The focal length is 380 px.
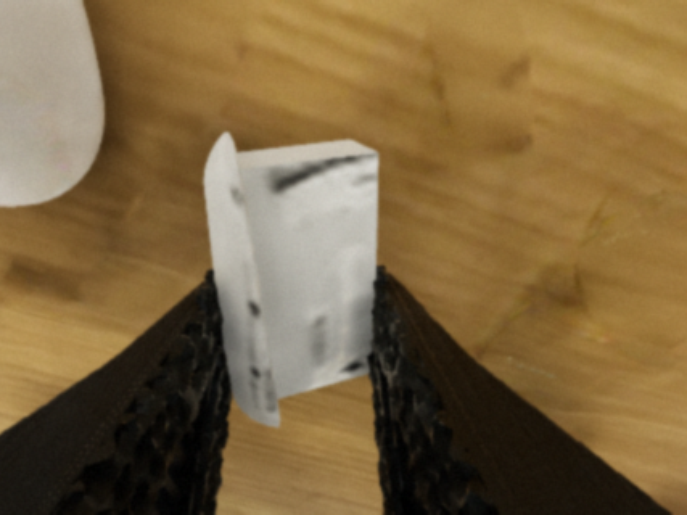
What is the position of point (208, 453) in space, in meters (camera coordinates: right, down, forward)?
(-0.024, 0.034, 0.065)

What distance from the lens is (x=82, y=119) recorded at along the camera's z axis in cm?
8.0

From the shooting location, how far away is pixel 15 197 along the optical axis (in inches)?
3.41

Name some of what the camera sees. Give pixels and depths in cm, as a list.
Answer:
- white battery pack (280,211): 6.2 cm

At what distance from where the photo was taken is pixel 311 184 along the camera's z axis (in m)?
0.062

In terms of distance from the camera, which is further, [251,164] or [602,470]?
[251,164]

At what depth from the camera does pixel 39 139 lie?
7.6cm

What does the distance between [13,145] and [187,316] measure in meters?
0.055

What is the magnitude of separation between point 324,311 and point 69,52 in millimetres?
72

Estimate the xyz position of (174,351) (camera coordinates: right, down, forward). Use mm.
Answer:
(-24, 13, 51)

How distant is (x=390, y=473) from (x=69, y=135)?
0.309 ft

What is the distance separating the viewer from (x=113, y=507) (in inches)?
1.44

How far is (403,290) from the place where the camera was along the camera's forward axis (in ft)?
0.235

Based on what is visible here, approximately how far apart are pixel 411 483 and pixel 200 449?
0.037m

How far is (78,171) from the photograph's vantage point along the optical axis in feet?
0.285

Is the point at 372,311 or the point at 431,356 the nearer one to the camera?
the point at 431,356

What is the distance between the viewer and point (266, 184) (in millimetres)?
60
